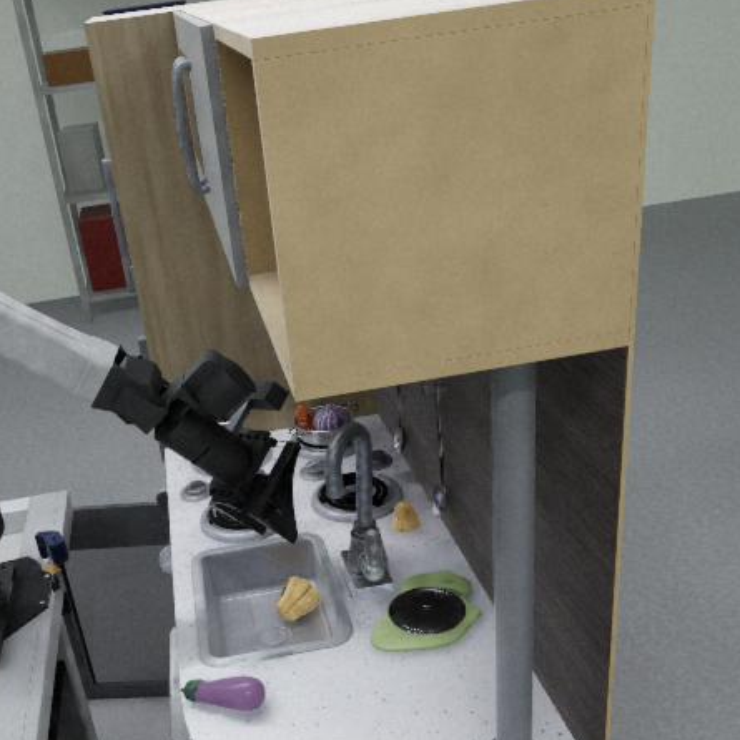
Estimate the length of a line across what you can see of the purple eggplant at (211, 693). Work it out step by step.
Physical size ≈ 9.4 cm
Opposite edges: (182, 693), (265, 693)
Size in the image = 265 - 182 = 83 px
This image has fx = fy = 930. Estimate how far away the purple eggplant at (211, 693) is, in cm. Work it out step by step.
Distance from the camera = focal length * physical size / size in the image = 930 * 9.4 / 83 = 105.3 cm
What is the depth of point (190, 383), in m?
1.034
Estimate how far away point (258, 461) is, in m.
1.091
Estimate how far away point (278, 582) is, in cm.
131.4
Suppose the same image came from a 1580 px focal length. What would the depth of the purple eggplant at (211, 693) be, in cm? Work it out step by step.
Distance from the camera = focal length * physical size / size in the image = 1580 * 9.4 / 83 = 178.9 cm
